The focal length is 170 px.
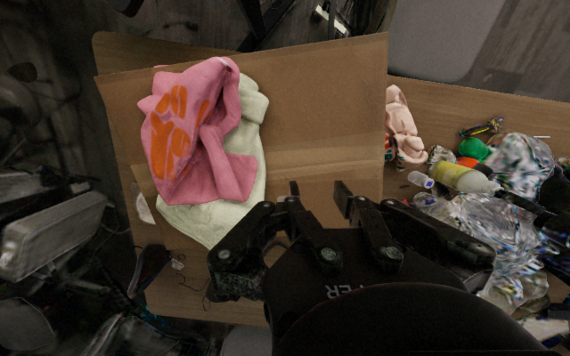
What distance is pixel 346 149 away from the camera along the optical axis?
0.302 m

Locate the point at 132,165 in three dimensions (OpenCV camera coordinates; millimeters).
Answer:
(-286, -23, 319)

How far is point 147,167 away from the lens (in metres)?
0.320

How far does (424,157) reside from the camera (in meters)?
0.463

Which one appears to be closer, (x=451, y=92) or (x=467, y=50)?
(x=451, y=92)

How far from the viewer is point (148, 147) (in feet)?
0.788

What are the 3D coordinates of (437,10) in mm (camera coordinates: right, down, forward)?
(493, -541, 550)

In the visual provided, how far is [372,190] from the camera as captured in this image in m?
0.328

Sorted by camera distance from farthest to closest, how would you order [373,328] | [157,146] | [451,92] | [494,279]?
[494,279] > [451,92] > [157,146] > [373,328]

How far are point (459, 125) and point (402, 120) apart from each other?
222 millimetres

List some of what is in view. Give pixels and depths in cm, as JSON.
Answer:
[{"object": "small translucent bottle", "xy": [425, 182], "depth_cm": 51.6}, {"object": "spray bottle", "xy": [447, 173], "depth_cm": 50.7}, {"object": "pink shirt", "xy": [172, 150], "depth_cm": 22.8}]

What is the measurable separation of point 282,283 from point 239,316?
104.7 centimetres

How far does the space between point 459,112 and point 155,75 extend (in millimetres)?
768

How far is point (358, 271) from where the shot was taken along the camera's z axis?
7.2 centimetres

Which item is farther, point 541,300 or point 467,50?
point 541,300

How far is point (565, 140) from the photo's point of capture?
1.757ft

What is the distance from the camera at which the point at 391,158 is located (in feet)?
1.781

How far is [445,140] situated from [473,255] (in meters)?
0.649
